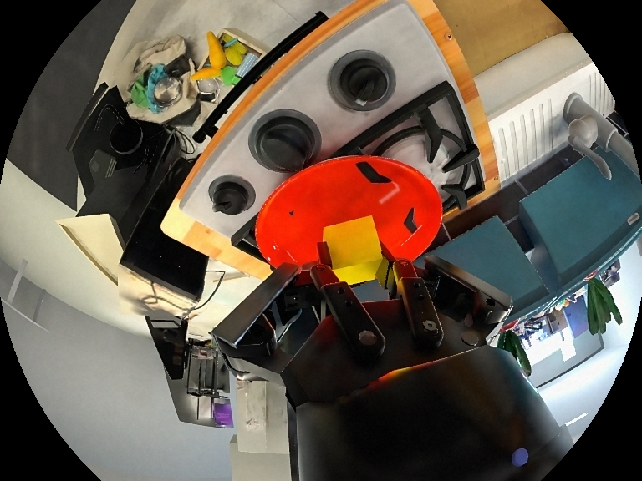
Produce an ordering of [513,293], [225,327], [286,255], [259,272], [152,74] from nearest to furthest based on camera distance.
[225,327], [513,293], [286,255], [259,272], [152,74]

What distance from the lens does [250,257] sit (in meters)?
0.319

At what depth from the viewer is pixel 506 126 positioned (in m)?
0.163

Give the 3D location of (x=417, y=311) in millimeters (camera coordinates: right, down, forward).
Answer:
(39, 28, 82)

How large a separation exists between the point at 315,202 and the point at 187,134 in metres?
0.759

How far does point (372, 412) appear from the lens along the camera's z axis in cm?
3.4

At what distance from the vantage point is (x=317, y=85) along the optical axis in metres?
0.135

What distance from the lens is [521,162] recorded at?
19.8 centimetres

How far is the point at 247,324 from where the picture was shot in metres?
0.076

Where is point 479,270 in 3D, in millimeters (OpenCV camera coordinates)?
(167, 31, 194)

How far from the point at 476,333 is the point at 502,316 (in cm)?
2.2

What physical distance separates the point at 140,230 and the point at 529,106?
0.729 m

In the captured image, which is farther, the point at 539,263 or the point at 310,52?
the point at 539,263

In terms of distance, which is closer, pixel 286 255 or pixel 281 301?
pixel 281 301

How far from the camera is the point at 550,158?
7.21 inches

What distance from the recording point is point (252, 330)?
0.078 meters

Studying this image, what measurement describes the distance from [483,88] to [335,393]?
329mm
